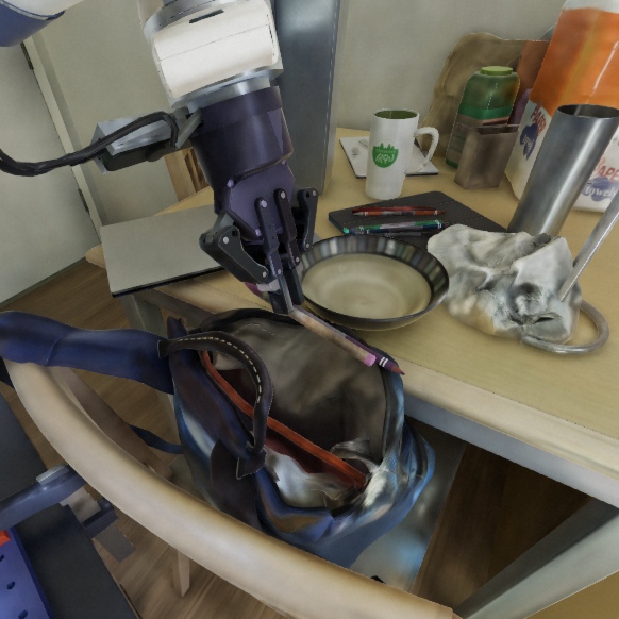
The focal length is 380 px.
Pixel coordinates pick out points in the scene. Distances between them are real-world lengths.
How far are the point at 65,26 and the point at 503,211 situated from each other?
183.6 centimetres

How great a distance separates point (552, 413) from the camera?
40.9cm

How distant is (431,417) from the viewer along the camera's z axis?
48.2 cm

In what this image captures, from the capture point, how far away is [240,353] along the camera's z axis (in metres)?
0.29

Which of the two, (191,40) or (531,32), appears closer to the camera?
(191,40)

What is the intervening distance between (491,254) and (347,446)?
1.127ft

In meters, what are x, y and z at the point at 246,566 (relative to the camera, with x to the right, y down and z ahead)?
(-0.035, 0.141, 0.189)

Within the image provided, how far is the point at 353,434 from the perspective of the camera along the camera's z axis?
40.9 cm

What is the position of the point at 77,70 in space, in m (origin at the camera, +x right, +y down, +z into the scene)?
(-1.020, -1.026, 1.660)

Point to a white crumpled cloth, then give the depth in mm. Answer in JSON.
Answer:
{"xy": [516, 278], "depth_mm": 486}

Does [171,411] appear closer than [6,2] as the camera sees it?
No

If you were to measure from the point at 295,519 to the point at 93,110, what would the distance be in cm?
208.3

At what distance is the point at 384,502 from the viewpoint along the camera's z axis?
0.33m

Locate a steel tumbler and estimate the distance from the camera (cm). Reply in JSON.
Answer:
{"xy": [571, 155], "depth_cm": 58.7}

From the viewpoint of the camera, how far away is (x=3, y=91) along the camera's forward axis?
1557 mm

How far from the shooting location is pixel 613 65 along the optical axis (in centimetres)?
64.9

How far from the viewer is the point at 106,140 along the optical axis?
24.5 cm

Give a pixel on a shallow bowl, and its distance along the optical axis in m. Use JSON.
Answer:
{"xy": [382, 285], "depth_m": 0.563}

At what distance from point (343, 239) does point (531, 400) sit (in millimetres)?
315

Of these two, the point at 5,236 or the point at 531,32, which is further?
the point at 5,236
